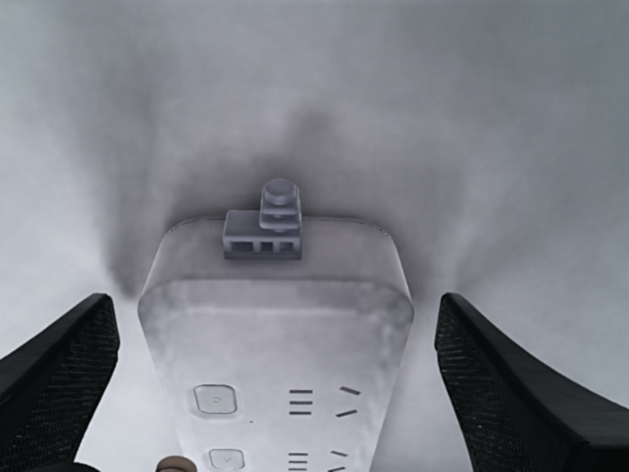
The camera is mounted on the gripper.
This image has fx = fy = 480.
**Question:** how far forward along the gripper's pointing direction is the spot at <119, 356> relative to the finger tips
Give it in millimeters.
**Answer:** 18 millimetres.

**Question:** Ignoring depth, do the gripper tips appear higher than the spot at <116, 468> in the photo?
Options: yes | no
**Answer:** yes

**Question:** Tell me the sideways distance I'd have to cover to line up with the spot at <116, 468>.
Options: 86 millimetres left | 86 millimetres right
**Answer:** 86 millimetres left

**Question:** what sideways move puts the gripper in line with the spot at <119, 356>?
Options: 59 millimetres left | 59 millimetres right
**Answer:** 59 millimetres left

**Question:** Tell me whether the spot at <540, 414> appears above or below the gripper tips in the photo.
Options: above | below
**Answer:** below

